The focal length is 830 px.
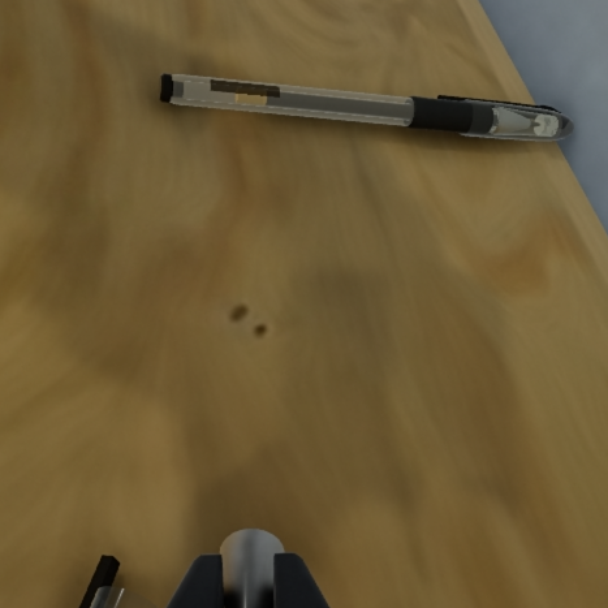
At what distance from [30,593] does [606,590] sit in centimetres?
13.0

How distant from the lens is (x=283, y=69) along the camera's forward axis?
289 mm

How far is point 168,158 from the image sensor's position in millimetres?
247

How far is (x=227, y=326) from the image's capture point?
21.6cm

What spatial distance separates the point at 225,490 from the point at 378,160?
129 mm

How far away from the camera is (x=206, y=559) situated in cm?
10.1

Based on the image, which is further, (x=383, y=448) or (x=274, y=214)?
(x=274, y=214)

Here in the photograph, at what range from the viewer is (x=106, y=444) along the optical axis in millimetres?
187

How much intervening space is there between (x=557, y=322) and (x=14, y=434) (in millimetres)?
156

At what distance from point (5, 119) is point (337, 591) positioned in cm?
15.9

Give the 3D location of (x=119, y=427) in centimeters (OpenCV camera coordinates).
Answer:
(-4.2, 2.8, 19.0)

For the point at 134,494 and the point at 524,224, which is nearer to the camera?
the point at 134,494

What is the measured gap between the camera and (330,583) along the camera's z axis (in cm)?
18.2

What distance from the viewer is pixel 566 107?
11.97 inches

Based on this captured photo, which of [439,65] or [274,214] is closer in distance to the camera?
[274,214]

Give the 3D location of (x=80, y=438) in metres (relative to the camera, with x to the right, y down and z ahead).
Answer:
(-0.050, 0.030, 0.186)

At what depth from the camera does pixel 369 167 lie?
10.61 inches
